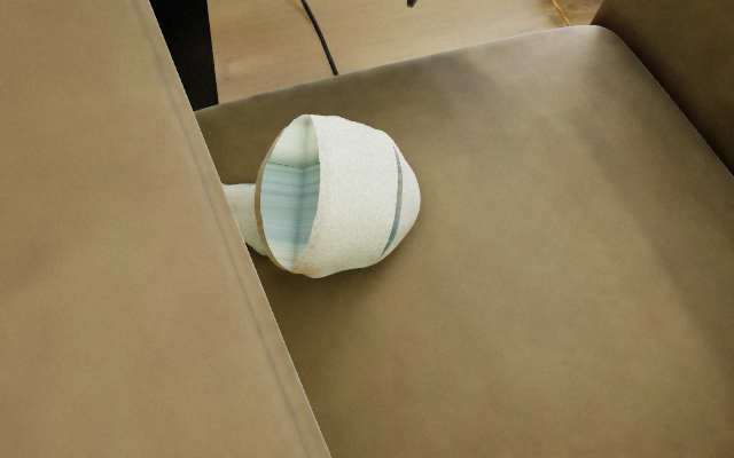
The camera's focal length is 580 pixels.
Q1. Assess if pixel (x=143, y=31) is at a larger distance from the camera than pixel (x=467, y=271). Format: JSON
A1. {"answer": false}

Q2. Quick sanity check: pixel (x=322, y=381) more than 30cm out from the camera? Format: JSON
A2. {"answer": true}

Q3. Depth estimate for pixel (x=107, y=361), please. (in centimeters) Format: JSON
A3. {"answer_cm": 18}

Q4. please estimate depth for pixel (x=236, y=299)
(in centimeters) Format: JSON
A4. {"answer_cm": 20}

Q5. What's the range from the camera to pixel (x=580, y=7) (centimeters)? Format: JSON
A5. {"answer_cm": 153}

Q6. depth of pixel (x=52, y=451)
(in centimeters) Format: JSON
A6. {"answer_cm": 16}

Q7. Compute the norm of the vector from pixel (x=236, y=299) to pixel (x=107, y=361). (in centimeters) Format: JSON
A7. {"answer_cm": 4}

